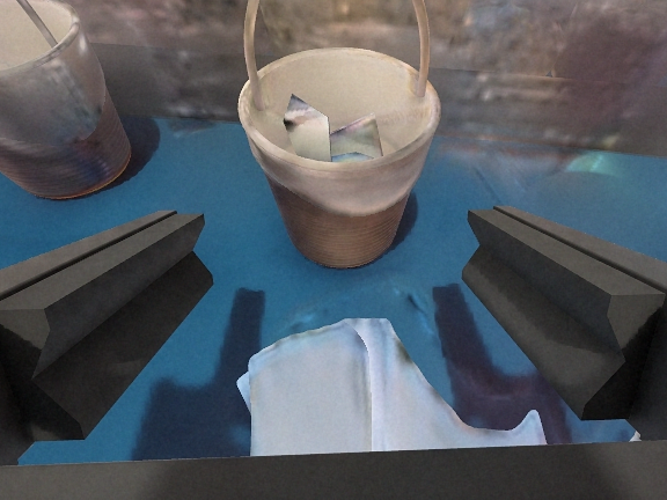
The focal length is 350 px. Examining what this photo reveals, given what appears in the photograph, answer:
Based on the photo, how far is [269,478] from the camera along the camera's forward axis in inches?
0.84

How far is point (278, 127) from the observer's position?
0.150m

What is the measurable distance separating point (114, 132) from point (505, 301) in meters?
0.199

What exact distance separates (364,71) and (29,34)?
0.548 ft

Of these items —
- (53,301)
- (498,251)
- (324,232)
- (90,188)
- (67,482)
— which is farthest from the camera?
(90,188)

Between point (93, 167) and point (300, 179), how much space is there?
13.1 centimetres

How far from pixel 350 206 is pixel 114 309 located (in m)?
0.075

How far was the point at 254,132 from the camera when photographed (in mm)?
113

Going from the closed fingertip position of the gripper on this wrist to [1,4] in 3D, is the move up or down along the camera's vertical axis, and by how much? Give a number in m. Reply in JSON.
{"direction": "up", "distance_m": 0.109}

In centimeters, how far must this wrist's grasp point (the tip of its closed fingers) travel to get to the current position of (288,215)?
3.7

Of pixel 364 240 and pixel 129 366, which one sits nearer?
pixel 129 366

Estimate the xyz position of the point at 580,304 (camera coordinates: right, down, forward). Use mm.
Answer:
(39, 8, 53)

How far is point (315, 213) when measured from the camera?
0.129 metres

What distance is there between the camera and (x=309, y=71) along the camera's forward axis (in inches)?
5.66

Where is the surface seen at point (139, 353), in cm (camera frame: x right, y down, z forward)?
(-3.5, 1.9, 6.8)

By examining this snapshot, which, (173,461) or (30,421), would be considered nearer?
(173,461)

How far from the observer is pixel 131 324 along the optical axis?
0.070 meters

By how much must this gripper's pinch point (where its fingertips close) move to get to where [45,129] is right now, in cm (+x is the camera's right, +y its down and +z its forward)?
(-12.2, -4.7, 4.5)

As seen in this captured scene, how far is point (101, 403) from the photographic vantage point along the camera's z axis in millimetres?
57

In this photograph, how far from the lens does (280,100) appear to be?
0.144 m

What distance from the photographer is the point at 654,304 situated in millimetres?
45

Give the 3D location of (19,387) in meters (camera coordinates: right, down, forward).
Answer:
(-0.042, 0.018, 0.051)

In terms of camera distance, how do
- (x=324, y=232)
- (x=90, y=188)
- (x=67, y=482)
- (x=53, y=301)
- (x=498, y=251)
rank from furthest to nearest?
(x=90, y=188) > (x=324, y=232) > (x=498, y=251) > (x=53, y=301) > (x=67, y=482)

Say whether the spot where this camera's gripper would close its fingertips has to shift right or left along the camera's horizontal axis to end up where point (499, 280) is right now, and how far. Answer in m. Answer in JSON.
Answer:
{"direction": "right", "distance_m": 0.039}

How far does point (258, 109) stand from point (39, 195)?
0.139 meters

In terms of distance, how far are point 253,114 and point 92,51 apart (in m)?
0.097

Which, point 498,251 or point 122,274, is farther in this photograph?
point 498,251
